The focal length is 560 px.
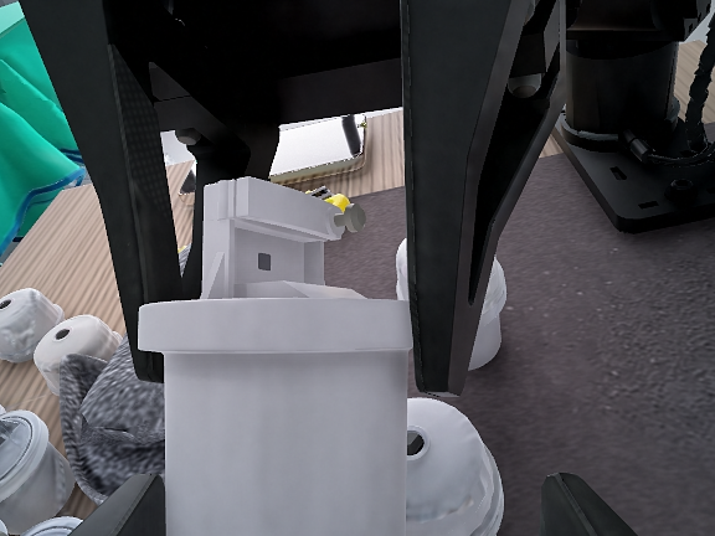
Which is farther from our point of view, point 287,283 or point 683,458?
point 683,458

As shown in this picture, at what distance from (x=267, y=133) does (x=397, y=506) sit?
101mm

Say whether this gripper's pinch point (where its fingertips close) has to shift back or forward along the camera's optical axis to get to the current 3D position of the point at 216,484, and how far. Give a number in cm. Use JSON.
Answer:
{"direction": "back", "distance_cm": 2.1}

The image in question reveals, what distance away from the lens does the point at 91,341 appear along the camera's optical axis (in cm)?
31.6

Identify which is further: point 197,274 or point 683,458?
point 683,458

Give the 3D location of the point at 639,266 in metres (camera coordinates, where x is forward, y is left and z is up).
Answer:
(0.290, -0.146, 0.001)

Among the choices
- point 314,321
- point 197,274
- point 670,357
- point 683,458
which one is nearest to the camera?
point 314,321

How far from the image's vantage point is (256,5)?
0.388 feet

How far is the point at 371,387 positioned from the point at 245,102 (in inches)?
3.43

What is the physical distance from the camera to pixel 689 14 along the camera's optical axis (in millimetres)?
281

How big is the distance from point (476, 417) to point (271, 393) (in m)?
0.190

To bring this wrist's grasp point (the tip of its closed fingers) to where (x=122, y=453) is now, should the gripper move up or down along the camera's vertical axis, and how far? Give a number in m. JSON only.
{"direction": "down", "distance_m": 0.049}

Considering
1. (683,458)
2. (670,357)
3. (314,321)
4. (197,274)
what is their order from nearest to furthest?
(314,321) < (197,274) < (683,458) < (670,357)

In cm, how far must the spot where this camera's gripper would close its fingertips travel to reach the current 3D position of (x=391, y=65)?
9.2

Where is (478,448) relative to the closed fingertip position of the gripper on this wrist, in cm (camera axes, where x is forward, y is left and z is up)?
(7.0, -3.7, -1.5)

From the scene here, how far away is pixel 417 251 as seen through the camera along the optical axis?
0.081m

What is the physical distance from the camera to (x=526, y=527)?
20.7cm

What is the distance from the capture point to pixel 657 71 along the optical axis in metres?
0.318

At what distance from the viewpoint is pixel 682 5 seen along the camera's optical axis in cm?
27.7

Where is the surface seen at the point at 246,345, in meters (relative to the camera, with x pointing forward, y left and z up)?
(0.073, 0.015, -0.010)

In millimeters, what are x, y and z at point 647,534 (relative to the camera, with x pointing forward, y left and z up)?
(196, -101, -93)

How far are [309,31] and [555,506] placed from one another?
108 millimetres

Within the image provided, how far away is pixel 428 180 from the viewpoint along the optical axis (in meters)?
0.080

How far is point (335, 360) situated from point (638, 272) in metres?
0.256

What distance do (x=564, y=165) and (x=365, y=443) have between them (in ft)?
1.108

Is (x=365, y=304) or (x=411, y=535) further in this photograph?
(x=411, y=535)

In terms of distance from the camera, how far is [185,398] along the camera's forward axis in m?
0.081
